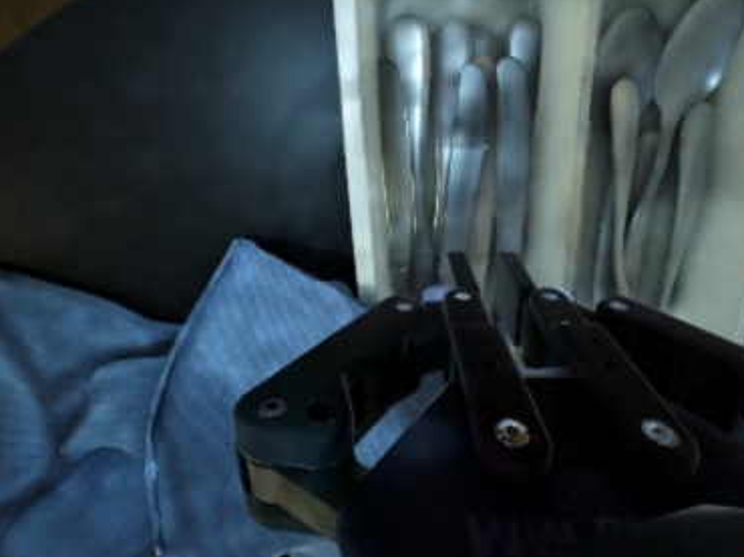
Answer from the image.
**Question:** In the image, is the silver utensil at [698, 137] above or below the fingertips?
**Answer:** above

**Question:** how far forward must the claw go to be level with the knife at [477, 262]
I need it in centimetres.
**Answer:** 5.0 centimetres

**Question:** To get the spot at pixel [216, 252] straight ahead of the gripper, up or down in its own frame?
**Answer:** down

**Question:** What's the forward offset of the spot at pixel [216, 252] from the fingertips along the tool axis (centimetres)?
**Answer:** 6.2 centimetres

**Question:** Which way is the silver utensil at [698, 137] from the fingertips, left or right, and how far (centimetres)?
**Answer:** right by 12.0 centimetres

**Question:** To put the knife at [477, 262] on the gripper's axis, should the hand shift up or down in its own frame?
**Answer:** down

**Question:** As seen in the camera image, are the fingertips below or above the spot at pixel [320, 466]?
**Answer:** above

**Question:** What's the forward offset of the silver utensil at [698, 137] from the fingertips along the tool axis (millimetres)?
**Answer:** 55 millimetres

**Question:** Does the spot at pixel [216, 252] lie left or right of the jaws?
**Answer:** left

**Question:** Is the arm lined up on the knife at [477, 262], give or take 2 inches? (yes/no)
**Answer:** yes

